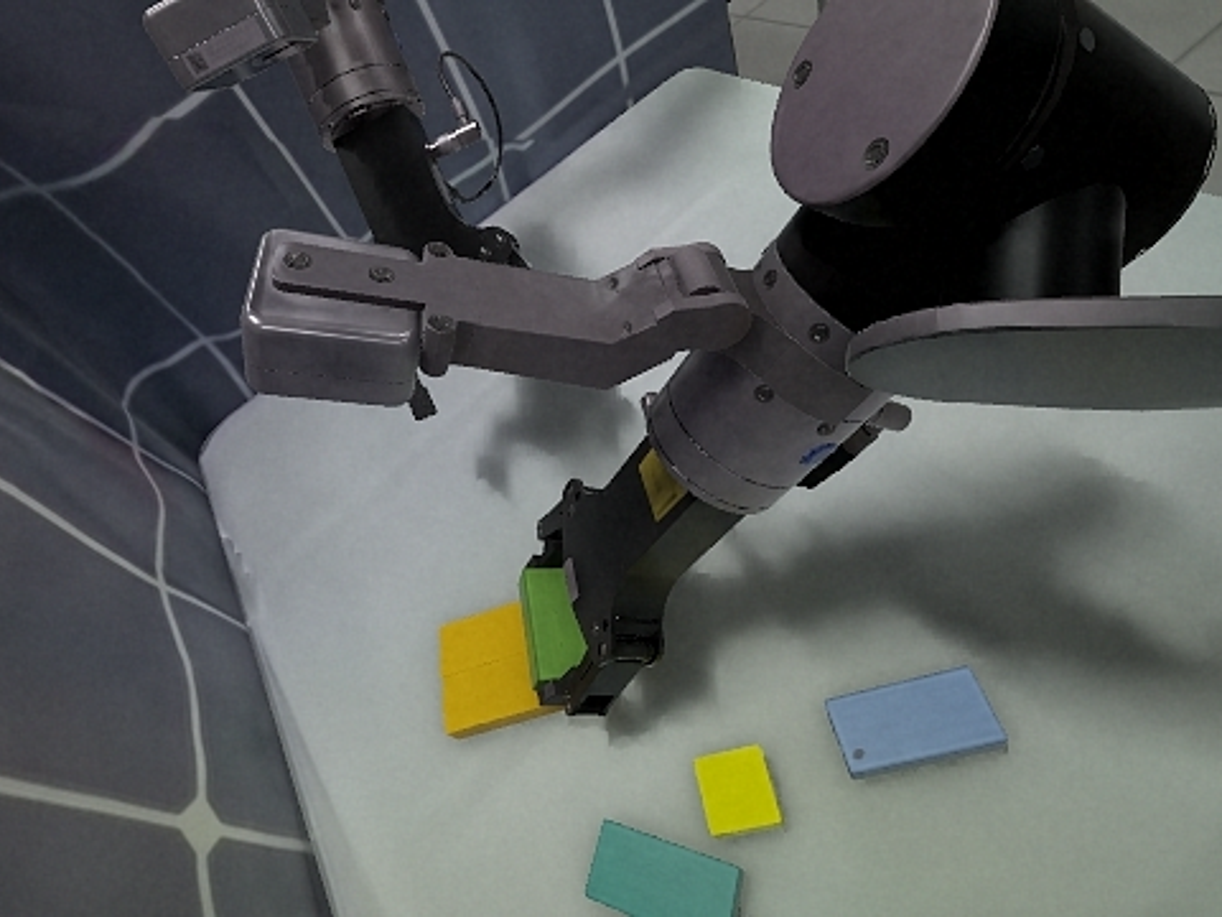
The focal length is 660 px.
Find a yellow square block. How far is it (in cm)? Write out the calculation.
Location: (749, 801)
Edges: (703, 800), (773, 784)
Size in the image = √((773 − 703)² + (800 − 784)²) = 72 px
Physical size ≈ 3.0 cm
Distance from the camera = focal length × physical size / size in the image = 660 × 3.0 / 72 = 27.5 cm
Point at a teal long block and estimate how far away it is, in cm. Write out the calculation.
Location: (658, 867)
Edges: (593, 858), (738, 910)
Size in the image = √((738 − 593)² + (910 − 858)²) = 154 px
Physical size ≈ 6.1 cm
Distance from the camera = focal length × physical size / size in the image = 660 × 6.1 / 154 = 26.1 cm
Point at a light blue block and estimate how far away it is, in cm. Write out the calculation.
Location: (925, 717)
Edges: (838, 742), (990, 705)
Size in the image = √((990 − 838)² + (742 − 705)²) = 156 px
Physical size ≈ 6.0 cm
Distance from the camera = focal length × physical size / size in the image = 660 × 6.0 / 156 = 25.4 cm
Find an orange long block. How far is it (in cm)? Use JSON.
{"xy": [462, 643], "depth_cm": 37.0}
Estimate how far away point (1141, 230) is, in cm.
15.3
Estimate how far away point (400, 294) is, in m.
0.166
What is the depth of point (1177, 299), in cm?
11.1
